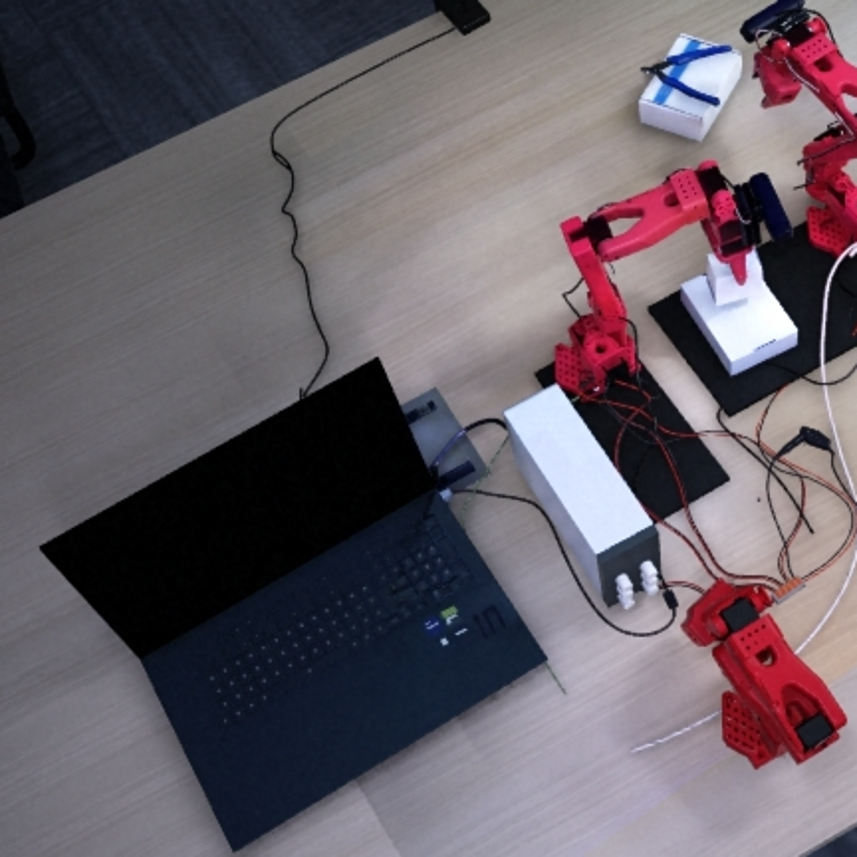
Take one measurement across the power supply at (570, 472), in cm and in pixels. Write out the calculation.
Real size ≈ 26.3 cm
Opposite edges: (523, 399), (649, 595)
Apparent size = √((649 − 523)² + (595 − 399)²) = 233 px
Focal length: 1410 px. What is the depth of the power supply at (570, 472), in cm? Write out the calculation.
Distance = focal length × real size / apparent size = 1410 × 26.3 / 233 = 159.2 cm
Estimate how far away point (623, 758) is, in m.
1.524
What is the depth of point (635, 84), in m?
1.991
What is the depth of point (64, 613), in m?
1.692
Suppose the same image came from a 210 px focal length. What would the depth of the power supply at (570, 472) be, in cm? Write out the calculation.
Distance = focal length × real size / apparent size = 210 × 26.3 / 233 = 23.7 cm
